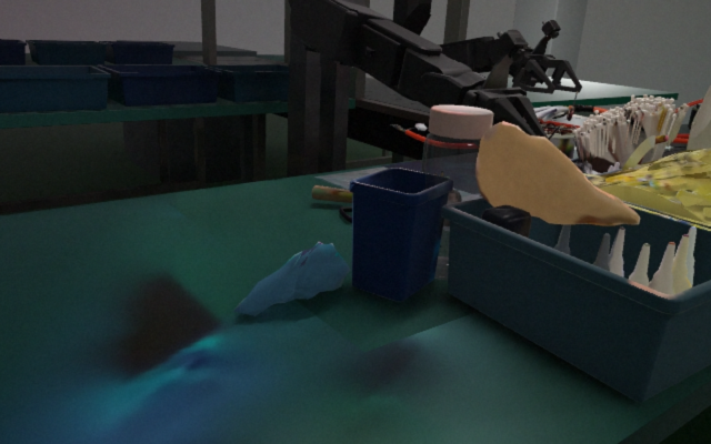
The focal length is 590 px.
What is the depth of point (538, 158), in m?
0.514
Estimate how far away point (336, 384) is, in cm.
44.1
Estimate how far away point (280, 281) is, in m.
0.526
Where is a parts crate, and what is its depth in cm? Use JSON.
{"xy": [129, 82], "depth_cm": 155.9}
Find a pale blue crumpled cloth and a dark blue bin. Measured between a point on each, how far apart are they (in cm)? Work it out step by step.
Pale blue crumpled cloth: pixel (322, 258), depth ≈ 53.8 cm
Dark blue bin: pixel (400, 218), depth ≈ 54.0 cm
Gap in the image plane ≈ 8.0 cm
Depth gap = 54.0 − 53.8 = 0.2 cm
Distance = √(gap in the image plane² + depth gap²) = √(8.0² + 0.2²) = 8.0 cm
